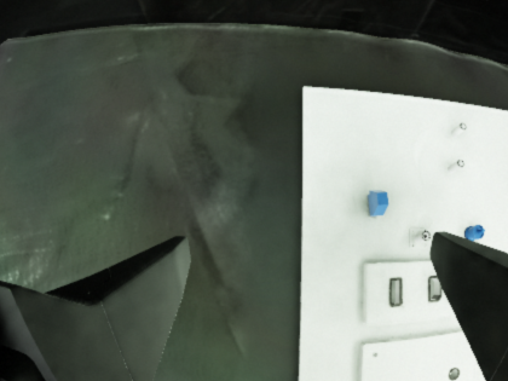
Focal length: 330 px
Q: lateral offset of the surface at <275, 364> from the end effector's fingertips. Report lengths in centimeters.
left by 1.7 cm
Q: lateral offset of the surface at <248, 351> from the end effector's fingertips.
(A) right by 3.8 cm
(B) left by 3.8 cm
(B)
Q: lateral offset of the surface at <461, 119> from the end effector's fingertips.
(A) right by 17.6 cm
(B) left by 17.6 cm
(A)
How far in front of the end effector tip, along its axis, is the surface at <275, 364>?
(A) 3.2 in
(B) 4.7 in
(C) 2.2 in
(A)
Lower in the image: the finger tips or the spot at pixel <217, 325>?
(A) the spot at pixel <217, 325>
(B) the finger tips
(A)
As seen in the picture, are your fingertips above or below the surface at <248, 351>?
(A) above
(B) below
(A)
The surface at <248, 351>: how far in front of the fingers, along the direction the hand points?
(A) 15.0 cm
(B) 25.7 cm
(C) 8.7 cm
(C)
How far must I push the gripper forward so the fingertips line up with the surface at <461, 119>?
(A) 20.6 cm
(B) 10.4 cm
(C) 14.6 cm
(A)
